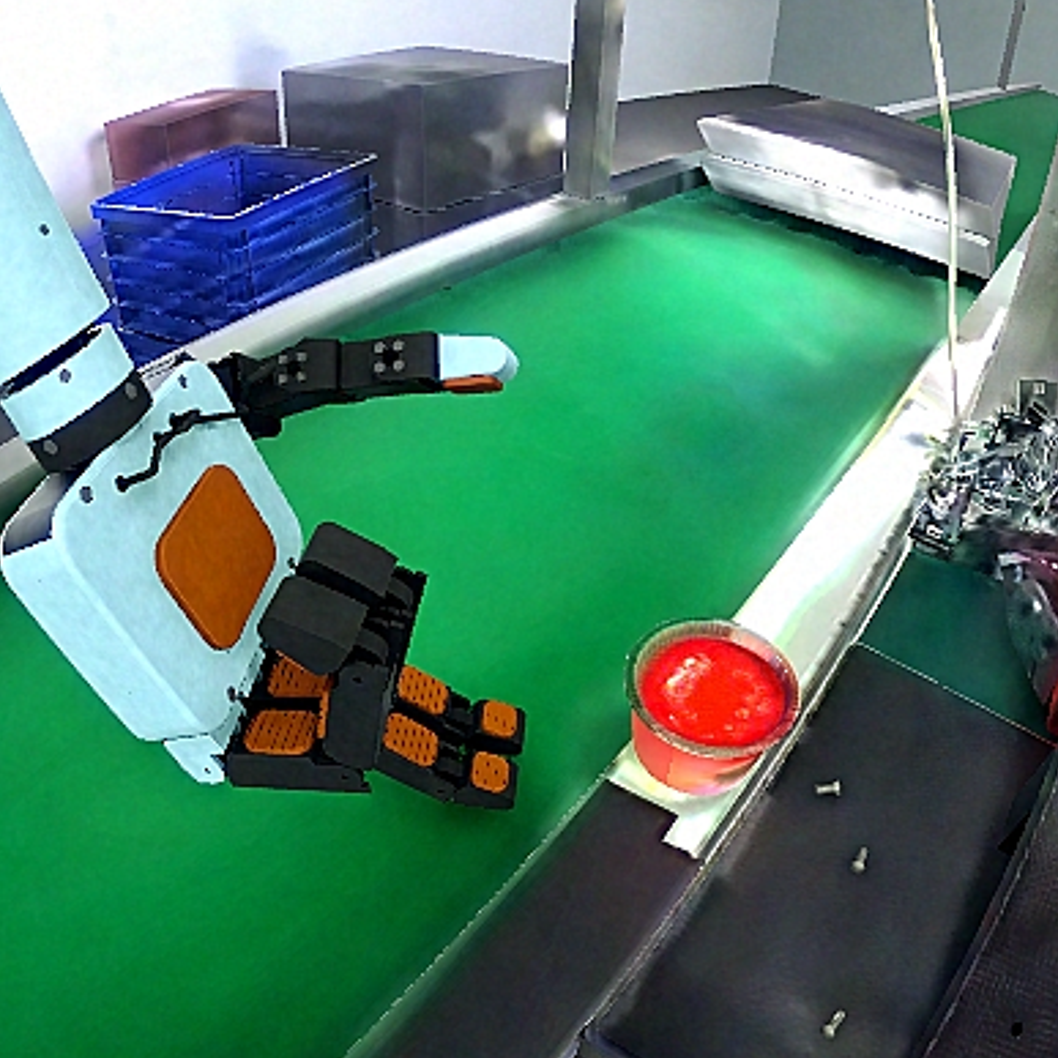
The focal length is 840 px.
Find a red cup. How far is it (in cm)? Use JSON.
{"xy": [673, 693], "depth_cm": 34.0}
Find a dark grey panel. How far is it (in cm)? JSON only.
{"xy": [1056, 950], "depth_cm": 28.4}
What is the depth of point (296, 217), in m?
1.50
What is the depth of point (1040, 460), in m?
0.49
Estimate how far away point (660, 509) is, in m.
0.54
